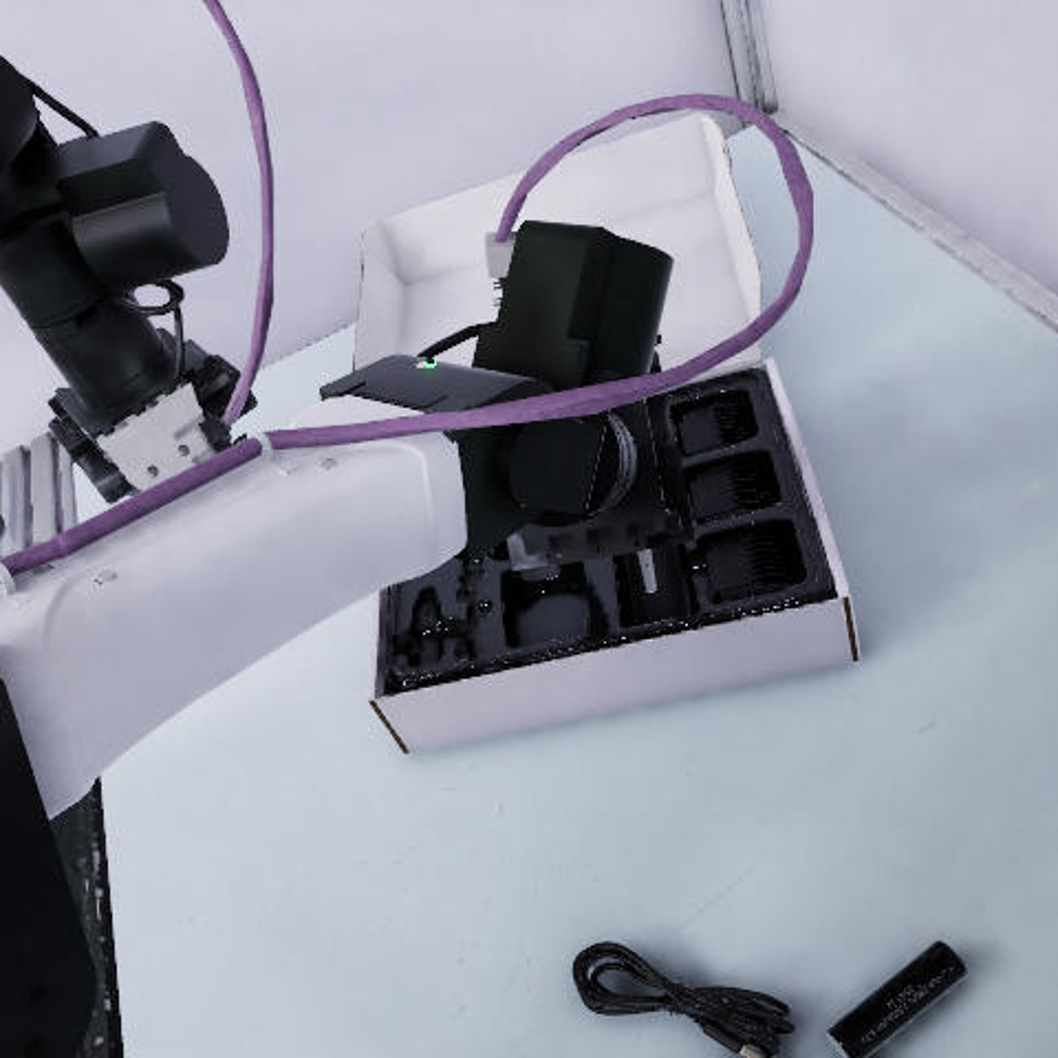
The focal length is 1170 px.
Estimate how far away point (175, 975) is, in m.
0.67
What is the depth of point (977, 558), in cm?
67.4
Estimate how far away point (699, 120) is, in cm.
90.0
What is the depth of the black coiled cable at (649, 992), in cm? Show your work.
Actual size ≈ 10.2 cm
Endpoints: (573, 966), (777, 1036)
Size in pixels = √((777 − 573)² + (1036 − 966)²) = 216 px
Depth = focal length × actual size / size in pixels = 1170 × 10.2 / 216 = 55.2 cm
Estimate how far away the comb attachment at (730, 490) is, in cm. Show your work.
Actual size ≈ 4.9 cm
Endpoints: (692, 500), (768, 481)
Size in pixels = √((768 − 692)² + (500 − 481)²) = 78 px
Depth = focal length × actual size / size in pixels = 1170 × 4.9 / 78 = 73.5 cm
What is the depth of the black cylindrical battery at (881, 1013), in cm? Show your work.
Actual size ≈ 6.8 cm
Endpoints: (837, 1050), (956, 953)
Size in pixels = √((956 − 837)² + (1050 − 953)²) = 154 px
Depth = focal length × actual size / size in pixels = 1170 × 6.8 / 154 = 51.7 cm
